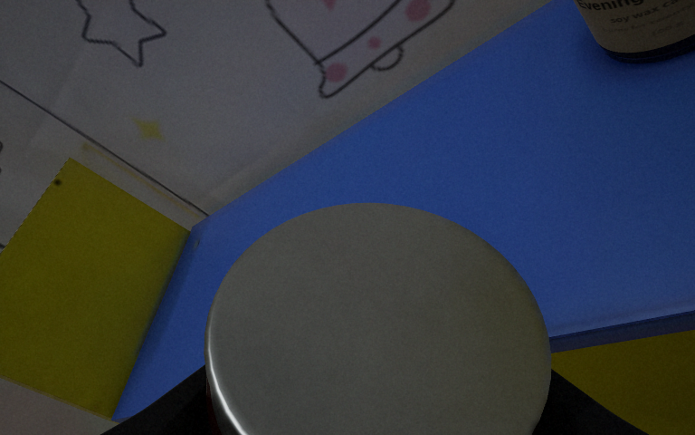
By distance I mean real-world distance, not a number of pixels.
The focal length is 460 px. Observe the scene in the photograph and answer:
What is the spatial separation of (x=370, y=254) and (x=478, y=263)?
0.80 inches

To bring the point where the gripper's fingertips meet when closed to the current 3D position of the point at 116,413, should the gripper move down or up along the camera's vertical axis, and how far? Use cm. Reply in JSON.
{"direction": "down", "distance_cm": 12.9}

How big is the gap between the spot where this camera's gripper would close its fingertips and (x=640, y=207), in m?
0.119

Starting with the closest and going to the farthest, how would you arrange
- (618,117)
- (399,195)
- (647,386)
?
(618,117) → (399,195) → (647,386)

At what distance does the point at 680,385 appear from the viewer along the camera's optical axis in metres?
0.353

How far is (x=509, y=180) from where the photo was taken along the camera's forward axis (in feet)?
0.708

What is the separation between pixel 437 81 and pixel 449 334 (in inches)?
10.28

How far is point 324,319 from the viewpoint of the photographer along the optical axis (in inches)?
3.04

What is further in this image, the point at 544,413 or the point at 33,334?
the point at 33,334

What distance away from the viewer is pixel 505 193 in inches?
8.41

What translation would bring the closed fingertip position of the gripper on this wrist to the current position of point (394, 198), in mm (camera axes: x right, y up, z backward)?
(22, 47, -161)

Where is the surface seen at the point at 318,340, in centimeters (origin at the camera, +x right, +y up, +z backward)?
(-0.5, -2.0, -7.4)

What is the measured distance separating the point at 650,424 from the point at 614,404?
0.028m

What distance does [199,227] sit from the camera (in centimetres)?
49.3

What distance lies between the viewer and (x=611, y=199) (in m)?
0.175

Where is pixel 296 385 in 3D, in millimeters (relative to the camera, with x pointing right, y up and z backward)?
(-8, -25, -69)

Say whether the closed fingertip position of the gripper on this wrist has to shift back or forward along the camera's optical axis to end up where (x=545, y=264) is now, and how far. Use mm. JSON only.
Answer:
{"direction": "forward", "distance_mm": 68}

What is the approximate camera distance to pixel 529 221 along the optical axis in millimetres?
196

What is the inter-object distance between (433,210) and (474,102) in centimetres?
7.3

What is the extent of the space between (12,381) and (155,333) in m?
0.108

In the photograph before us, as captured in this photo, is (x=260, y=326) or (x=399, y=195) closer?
(x=260, y=326)

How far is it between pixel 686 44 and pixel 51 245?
1.514ft

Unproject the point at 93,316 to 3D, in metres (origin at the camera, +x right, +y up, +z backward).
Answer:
(-0.225, -0.088, -0.411)

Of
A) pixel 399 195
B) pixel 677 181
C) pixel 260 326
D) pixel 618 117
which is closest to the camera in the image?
pixel 260 326

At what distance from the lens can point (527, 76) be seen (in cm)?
24.7

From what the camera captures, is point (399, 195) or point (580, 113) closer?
point (580, 113)

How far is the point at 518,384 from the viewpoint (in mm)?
70
